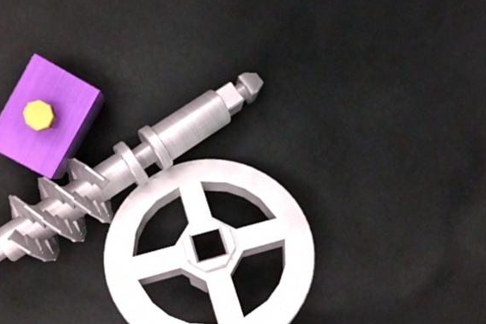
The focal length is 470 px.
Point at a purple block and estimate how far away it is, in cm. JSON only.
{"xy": [43, 119], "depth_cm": 14.8}
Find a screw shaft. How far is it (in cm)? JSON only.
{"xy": [201, 119], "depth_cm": 16.8}
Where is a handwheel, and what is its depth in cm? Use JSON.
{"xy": [205, 255], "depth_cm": 17.7}
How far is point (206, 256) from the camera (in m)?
0.177
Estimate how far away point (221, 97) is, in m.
0.170
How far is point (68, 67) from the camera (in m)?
0.175
